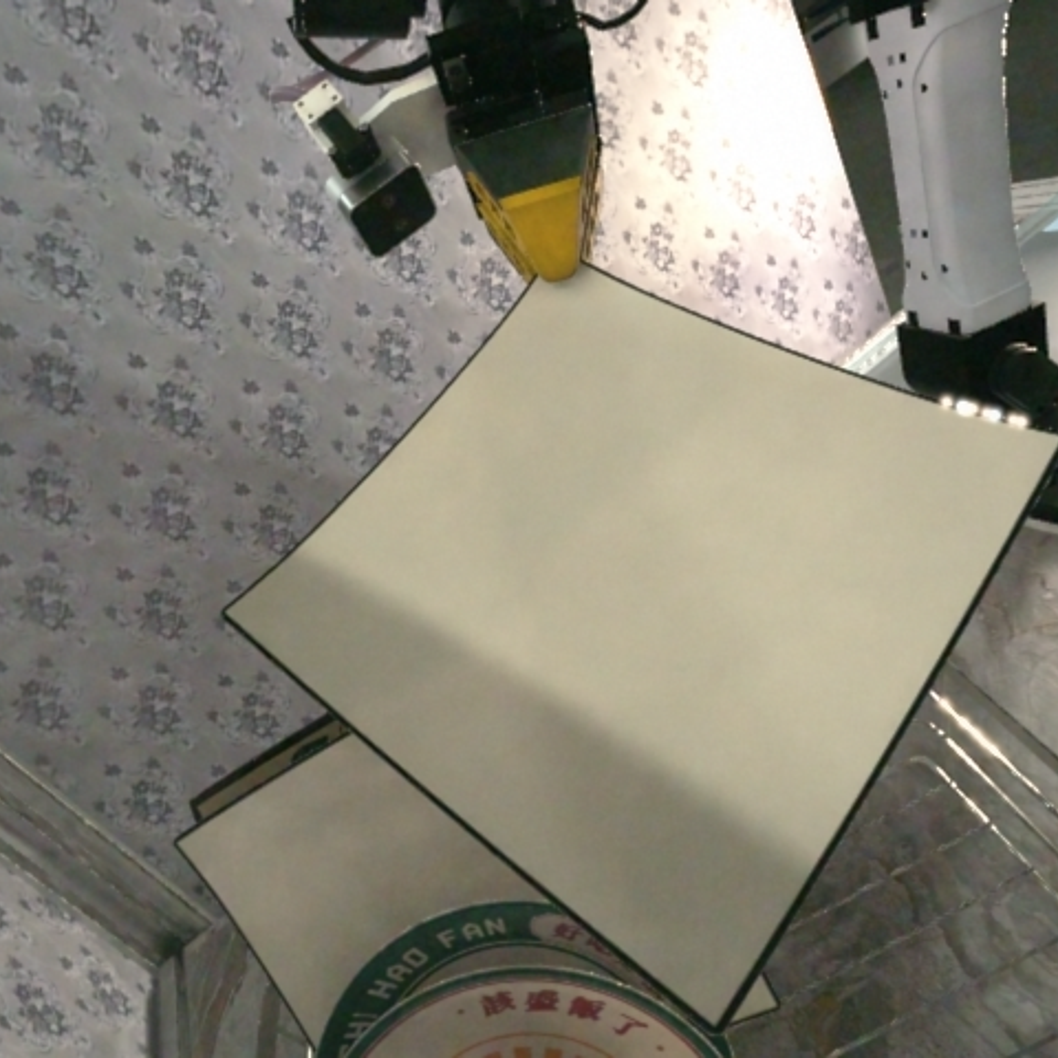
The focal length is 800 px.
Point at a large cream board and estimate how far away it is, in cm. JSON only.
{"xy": [631, 479], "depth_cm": 31.0}
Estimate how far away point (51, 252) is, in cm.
58.2
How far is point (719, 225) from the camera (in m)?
0.815
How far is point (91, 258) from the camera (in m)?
0.593
